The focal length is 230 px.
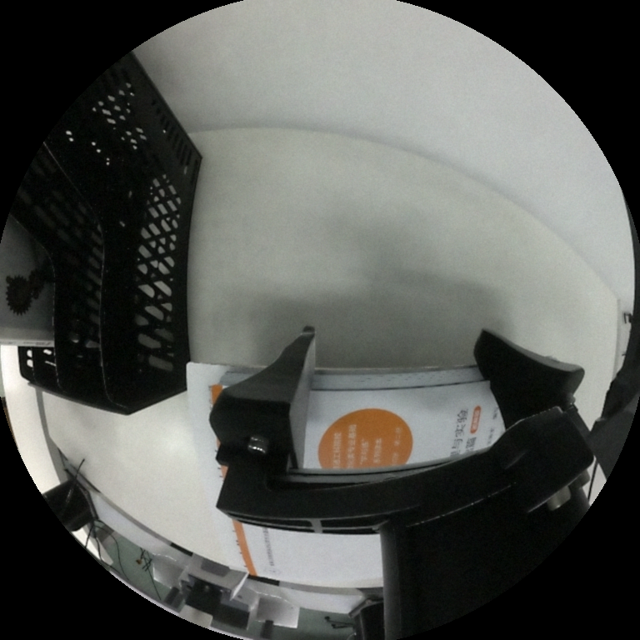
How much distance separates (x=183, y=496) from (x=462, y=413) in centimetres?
29.7

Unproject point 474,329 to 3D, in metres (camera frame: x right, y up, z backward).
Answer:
(0.148, -0.009, -0.182)

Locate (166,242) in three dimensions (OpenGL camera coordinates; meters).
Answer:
(-0.127, 0.064, -0.150)

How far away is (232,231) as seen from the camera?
0.618 feet

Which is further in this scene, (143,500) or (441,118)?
(143,500)

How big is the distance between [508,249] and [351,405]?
0.246 metres

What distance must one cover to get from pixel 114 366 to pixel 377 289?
199 mm

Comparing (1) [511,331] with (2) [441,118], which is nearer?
(2) [441,118]

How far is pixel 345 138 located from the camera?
0.192 meters

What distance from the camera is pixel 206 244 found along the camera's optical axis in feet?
0.618

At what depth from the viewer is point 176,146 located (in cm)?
13.9

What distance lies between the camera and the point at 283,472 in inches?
2.08

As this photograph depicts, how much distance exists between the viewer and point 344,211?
0.188 meters

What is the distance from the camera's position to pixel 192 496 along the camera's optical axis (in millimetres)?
176

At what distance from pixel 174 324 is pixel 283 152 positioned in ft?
0.663

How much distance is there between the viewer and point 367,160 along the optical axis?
0.191 meters
